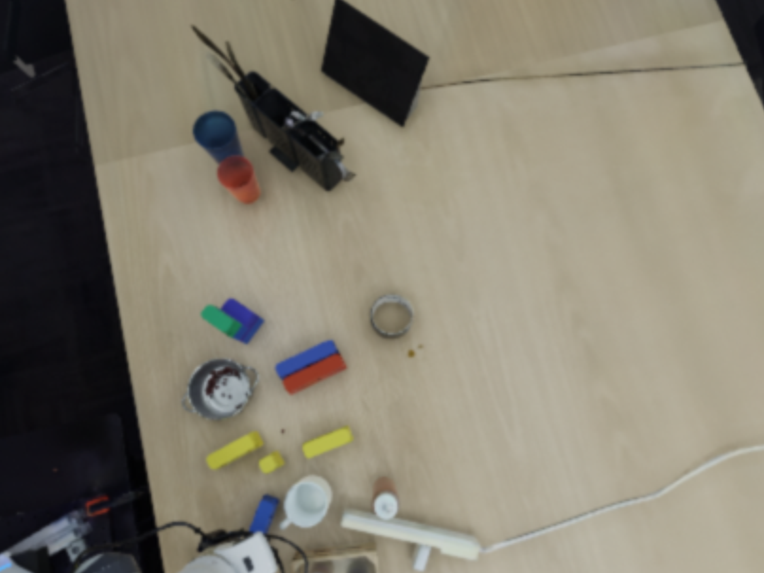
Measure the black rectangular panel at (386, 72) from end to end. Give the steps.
Physical size: about 23.9 cm
Edge pixels: (328, 34), (419, 94)
Size in pixels = sqrt((419 - 328)^2 + (94 - 34)^2) = 109 px
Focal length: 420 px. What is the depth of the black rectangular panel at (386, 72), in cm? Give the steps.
Distance = focal length * physical size / size in pixels = 420 * 23.9 / 109 = 92.1 cm
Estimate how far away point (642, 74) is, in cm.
99.7
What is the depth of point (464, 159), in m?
0.960
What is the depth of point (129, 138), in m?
0.961
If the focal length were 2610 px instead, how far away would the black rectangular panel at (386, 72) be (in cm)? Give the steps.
Distance = focal length * physical size / size in pixels = 2610 * 23.9 / 109 = 572.3 cm
